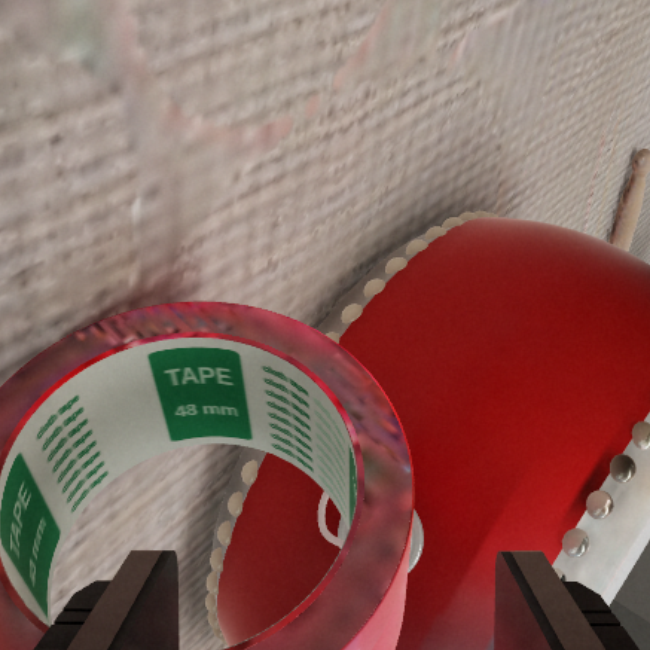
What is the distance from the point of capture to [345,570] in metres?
0.186

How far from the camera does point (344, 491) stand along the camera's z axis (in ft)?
0.768

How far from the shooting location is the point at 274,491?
31.7cm

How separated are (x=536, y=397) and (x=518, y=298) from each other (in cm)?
3.9

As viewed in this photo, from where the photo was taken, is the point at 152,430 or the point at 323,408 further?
the point at 152,430

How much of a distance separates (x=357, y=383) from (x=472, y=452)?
84 mm

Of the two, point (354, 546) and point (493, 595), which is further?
point (493, 595)

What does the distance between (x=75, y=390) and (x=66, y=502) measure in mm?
36

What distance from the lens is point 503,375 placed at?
29.6cm

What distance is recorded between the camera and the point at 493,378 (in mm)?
295

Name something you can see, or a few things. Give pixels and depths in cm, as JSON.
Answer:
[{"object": "wooden drumstick", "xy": [634, 191], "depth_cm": 61.9}, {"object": "red tape roll", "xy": [338, 646], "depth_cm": 17.6}]

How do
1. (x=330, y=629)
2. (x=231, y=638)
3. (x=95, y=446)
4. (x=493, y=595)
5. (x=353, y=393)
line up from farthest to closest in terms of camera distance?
(x=231, y=638), (x=493, y=595), (x=95, y=446), (x=353, y=393), (x=330, y=629)

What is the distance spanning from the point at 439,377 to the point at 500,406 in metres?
0.022

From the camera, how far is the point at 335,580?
0.185 meters

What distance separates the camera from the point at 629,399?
0.965 feet

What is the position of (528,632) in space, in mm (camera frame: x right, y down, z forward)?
(28, 42, 125)

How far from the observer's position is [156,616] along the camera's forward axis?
0.134 m

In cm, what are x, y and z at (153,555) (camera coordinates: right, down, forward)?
(-2.7, 3.6, 14.4)
